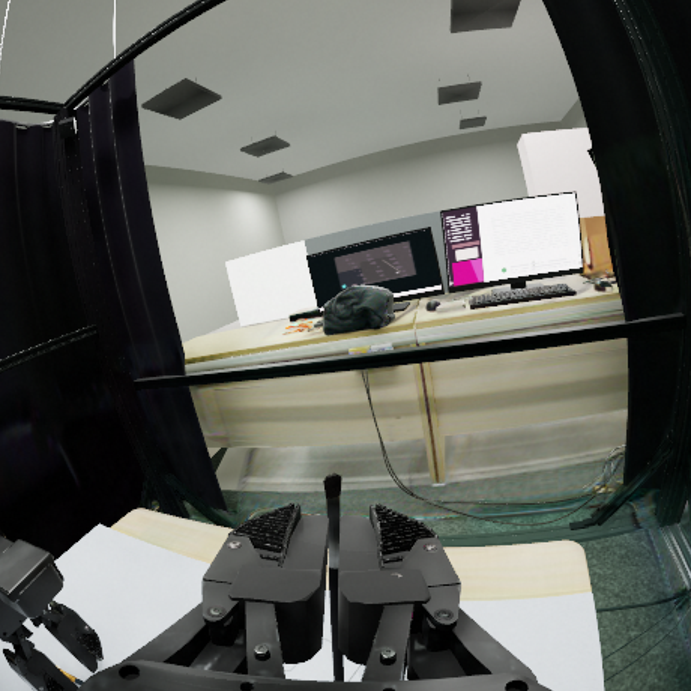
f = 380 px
Please tell me the depth of pixel (x=78, y=430) as seen from the camera. (in mm) 1421
Please tell me the depth of pixel (x=23, y=239) as seen from the camera. (in mm) 1194
Please tell me the depth of pixel (x=117, y=386) as seen from the camera. (in mm) 1318
